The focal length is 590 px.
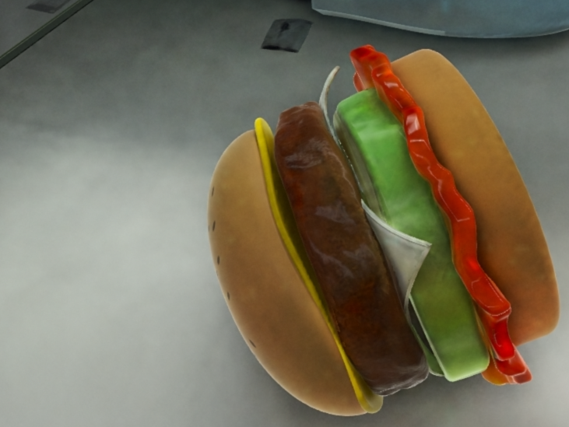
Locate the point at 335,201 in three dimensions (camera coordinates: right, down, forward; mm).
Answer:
(9, -2, 107)

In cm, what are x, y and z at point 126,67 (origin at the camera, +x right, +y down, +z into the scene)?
(-7.1, -6.5, 25.9)

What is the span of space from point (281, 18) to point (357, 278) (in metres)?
0.203

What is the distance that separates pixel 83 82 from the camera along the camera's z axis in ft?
0.832

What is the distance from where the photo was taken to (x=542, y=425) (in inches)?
5.70

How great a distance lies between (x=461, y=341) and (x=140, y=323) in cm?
9.3

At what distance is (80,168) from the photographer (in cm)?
21.7

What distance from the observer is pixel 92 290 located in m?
0.179

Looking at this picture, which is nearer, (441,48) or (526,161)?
(526,161)

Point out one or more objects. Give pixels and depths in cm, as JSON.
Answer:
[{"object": "toy burger", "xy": [286, 267], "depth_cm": 10.8}]

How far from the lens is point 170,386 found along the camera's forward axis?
15.7 centimetres

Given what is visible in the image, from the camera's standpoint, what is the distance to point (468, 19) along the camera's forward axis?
236mm

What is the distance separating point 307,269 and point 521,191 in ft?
0.130

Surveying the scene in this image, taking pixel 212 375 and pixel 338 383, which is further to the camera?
pixel 212 375

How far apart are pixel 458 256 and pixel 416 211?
0.40 inches

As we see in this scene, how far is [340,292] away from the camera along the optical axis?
106mm

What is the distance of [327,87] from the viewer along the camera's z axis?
0.436 feet

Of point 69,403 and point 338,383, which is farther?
point 69,403
